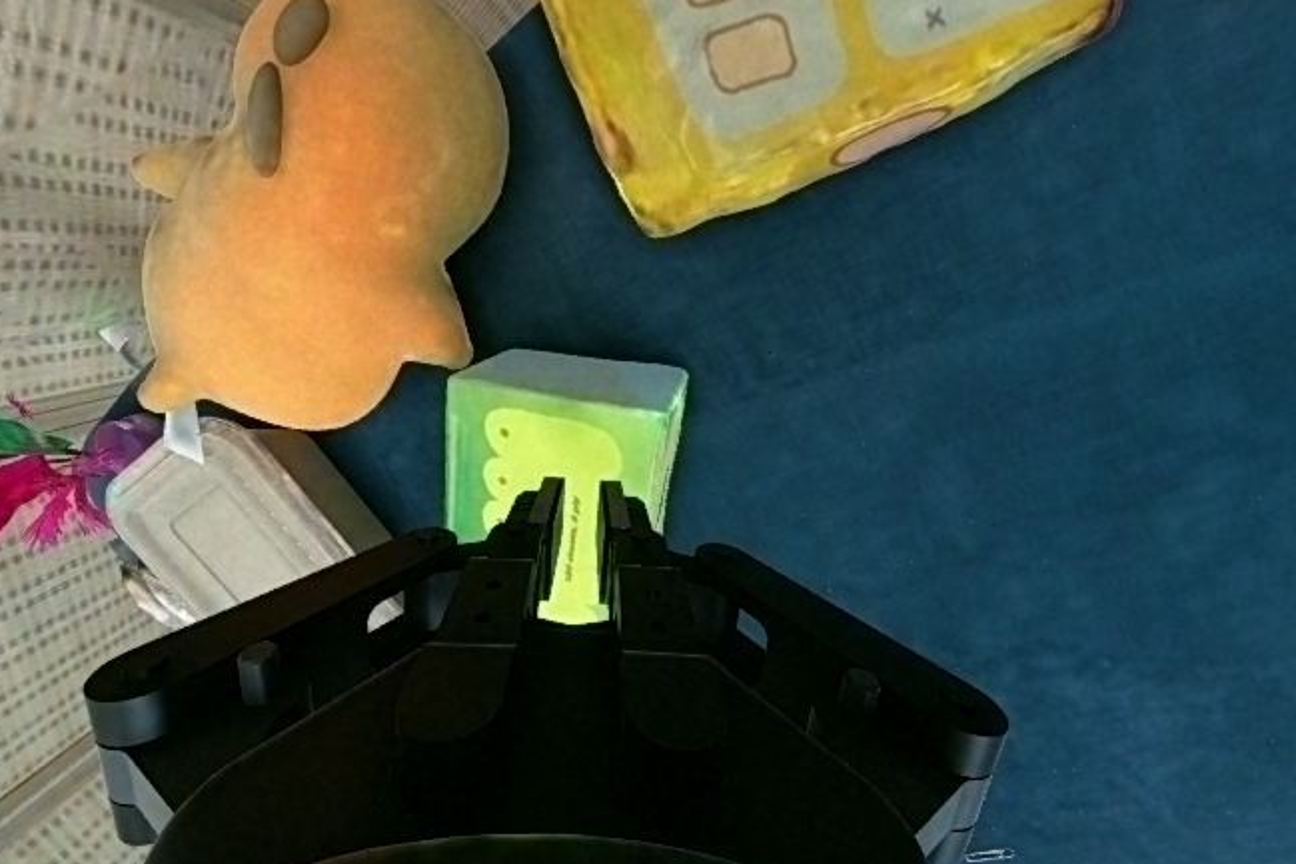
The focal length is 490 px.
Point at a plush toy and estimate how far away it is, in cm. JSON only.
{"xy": [298, 266], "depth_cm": 18.6}
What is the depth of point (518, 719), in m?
0.07
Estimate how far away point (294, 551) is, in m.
0.27
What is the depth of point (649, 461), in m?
0.19
